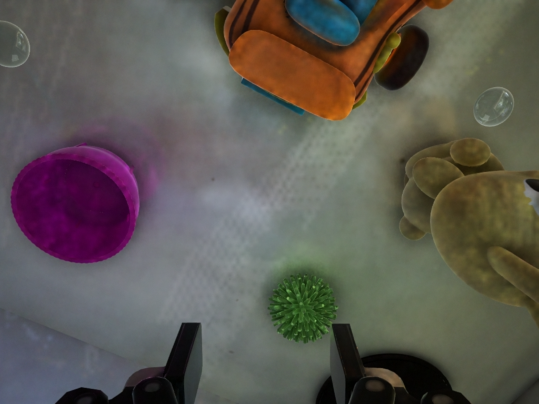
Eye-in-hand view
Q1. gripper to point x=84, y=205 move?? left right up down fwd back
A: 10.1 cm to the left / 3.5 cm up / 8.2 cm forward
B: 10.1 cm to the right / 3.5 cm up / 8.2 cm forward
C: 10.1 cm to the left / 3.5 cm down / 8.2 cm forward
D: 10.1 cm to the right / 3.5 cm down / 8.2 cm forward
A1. A

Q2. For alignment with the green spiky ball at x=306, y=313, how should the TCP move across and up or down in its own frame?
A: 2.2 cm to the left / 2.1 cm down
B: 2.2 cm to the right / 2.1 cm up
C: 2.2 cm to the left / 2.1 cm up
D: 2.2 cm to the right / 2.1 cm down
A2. D

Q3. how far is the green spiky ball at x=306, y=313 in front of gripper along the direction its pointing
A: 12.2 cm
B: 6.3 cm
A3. B

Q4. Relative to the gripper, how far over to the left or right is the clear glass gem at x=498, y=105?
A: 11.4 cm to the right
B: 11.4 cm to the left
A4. A

